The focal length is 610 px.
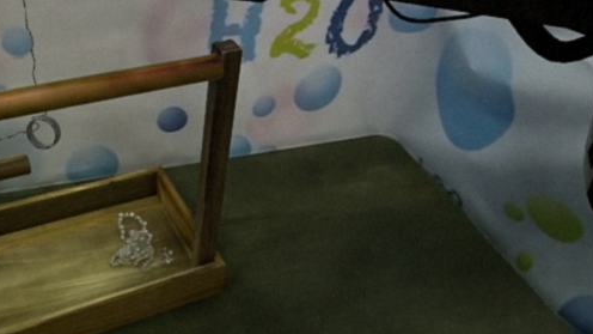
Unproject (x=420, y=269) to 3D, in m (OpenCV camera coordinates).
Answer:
(0.119, 0.103, 0.638)

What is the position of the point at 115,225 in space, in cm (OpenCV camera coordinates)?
(-18.7, 6.1, 60.1)

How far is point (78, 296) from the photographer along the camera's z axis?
52.5 cm

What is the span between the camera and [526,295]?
25.11 inches

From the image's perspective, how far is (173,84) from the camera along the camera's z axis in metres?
0.40

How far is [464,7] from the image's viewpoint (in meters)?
0.17

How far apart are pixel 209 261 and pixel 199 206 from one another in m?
0.06

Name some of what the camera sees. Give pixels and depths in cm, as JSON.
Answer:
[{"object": "wooden jewelry holder tray", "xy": [5, 255], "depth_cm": 54.3}]

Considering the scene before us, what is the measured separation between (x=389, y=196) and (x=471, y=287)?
13.8 cm

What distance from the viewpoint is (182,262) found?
1.901 feet

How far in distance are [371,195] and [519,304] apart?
7.25 inches

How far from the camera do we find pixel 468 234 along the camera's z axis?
69.4 cm

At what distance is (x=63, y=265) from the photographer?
548 mm

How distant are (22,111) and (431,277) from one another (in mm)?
436

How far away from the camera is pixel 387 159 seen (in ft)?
2.55
